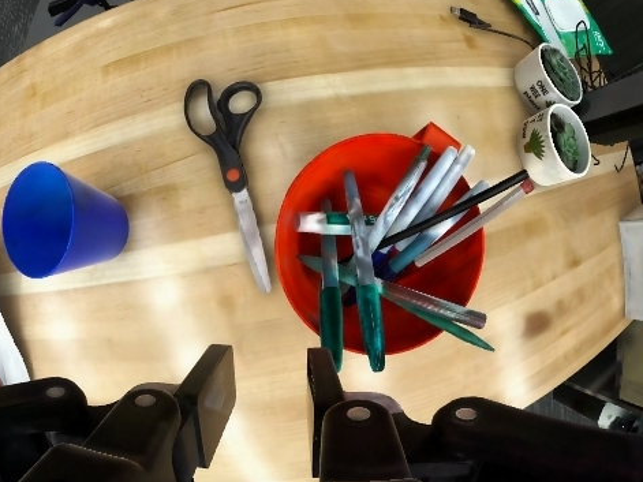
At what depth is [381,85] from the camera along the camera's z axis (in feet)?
0.871

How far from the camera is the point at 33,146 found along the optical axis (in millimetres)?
218

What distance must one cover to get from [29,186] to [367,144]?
254mm

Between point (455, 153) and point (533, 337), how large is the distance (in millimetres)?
259

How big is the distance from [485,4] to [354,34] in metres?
0.229

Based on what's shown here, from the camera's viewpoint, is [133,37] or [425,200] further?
[133,37]

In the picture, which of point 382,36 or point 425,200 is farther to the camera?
point 382,36

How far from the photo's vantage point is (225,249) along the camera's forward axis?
246 millimetres

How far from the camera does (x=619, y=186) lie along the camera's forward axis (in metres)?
0.314

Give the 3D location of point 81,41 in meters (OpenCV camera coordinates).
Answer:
(-0.287, -0.235, 0.225)

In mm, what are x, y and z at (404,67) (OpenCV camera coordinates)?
(90, -175, 269)

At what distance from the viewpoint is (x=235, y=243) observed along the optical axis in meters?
0.247

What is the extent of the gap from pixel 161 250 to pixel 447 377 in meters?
0.296

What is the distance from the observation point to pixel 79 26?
0.733 ft

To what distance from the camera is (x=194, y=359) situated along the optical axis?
0.241 m

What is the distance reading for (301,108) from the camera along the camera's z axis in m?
0.255
